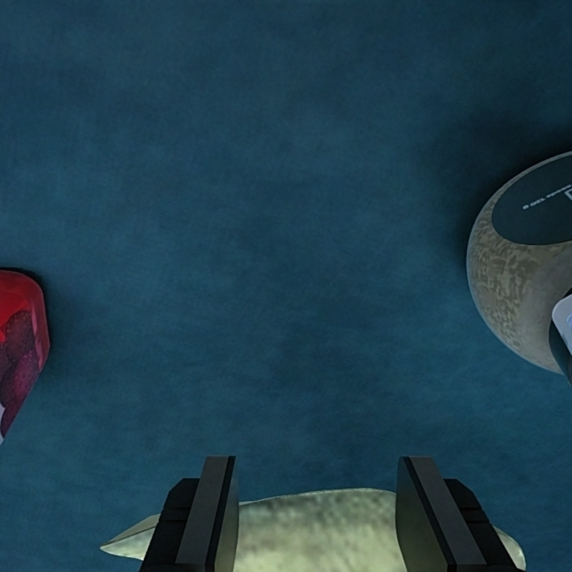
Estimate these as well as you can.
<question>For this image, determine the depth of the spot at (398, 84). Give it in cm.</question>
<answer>23.2 centimetres</answer>
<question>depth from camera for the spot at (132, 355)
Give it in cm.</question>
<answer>31.7 centimetres</answer>
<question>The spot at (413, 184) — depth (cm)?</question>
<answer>25.7 centimetres</answer>
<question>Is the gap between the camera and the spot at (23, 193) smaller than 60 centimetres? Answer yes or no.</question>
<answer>yes</answer>
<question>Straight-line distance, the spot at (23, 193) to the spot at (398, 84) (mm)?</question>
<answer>179 millimetres</answer>
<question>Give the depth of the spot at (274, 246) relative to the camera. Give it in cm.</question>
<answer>27.6 centimetres</answer>
